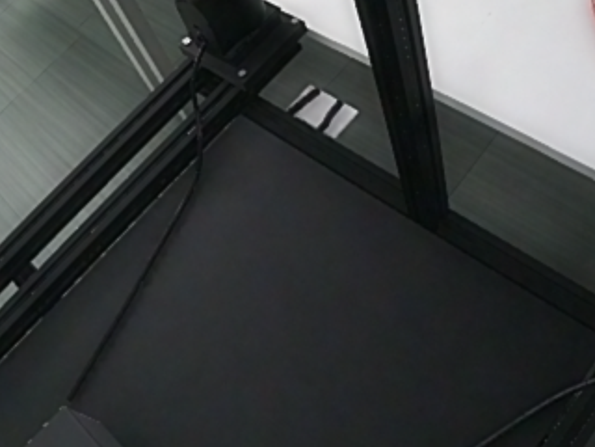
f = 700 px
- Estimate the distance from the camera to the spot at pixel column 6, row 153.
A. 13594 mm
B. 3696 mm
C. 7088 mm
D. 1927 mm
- D
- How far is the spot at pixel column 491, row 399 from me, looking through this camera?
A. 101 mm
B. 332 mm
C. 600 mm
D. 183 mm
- C
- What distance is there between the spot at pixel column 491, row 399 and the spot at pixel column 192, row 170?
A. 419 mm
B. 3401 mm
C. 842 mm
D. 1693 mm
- A
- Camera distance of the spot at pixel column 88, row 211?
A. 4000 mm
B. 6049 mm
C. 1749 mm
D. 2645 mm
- C
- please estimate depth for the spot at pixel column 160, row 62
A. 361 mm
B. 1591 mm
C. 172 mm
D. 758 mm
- B
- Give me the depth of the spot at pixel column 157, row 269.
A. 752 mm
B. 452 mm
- A
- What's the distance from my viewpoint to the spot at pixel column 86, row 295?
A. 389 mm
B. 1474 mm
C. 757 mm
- C
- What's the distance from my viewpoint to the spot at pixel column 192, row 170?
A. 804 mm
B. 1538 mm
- A
